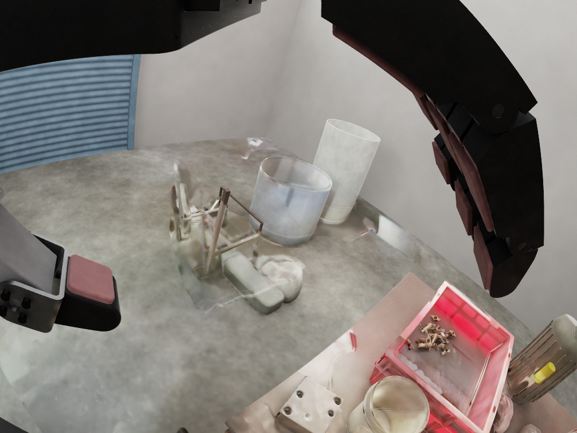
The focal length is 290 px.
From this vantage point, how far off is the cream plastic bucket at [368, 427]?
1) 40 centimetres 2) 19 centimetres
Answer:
1
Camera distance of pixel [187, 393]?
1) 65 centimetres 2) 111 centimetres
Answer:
2
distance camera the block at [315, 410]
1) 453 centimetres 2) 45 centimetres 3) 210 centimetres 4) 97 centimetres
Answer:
2
